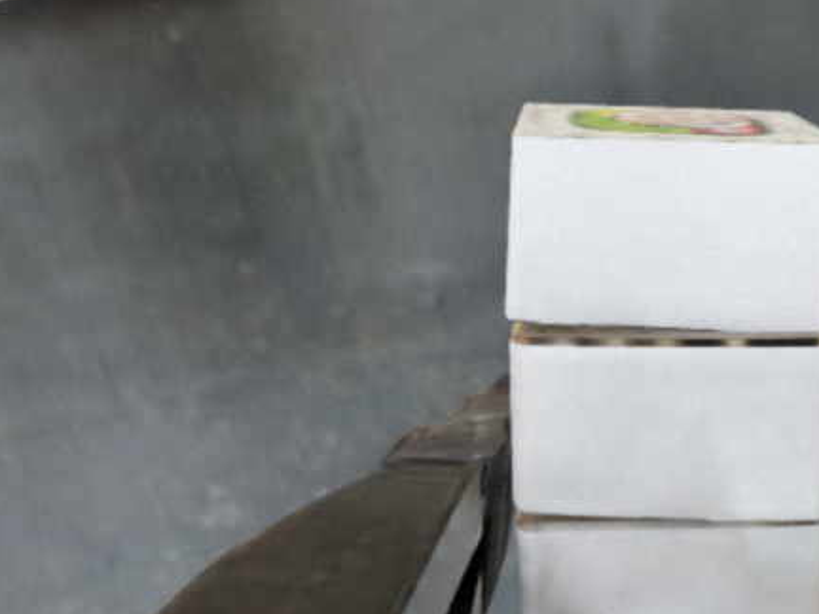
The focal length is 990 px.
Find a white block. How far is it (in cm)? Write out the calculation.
Pixel: (571, 427)
Edges: (672, 519), (675, 330)
Apparent size = √((675 - 672)² + (519 - 330)²) = 189 px
Real size ≈ 2.2 cm
Distance = focal length · real size / apparent size = 990 · 2.2 / 189 = 11.5 cm
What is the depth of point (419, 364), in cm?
20.1
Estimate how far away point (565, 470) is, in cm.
11.3
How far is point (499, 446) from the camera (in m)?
0.124
